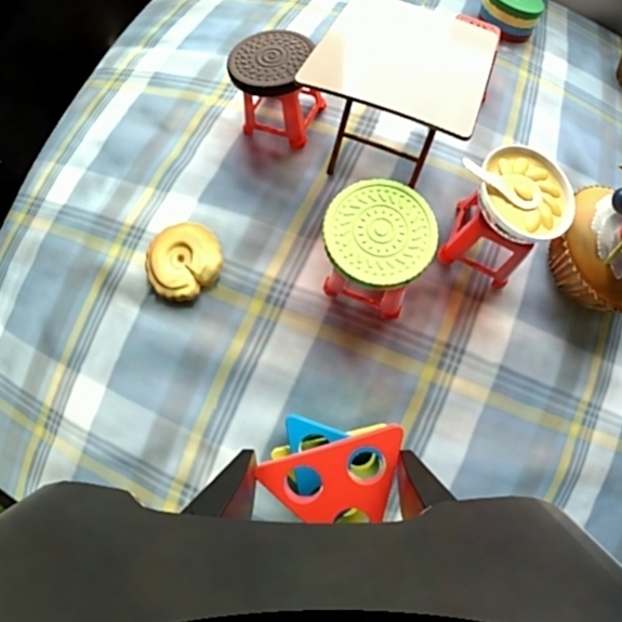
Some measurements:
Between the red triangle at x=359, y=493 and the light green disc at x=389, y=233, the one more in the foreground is the red triangle.
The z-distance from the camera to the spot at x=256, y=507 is 17 centimetres.
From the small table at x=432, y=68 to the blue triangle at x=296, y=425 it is 15 centimetres.
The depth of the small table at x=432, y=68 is 13 centimetres.
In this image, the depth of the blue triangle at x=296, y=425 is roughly 15 centimetres.
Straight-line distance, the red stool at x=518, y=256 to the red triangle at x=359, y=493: 12 centimetres.
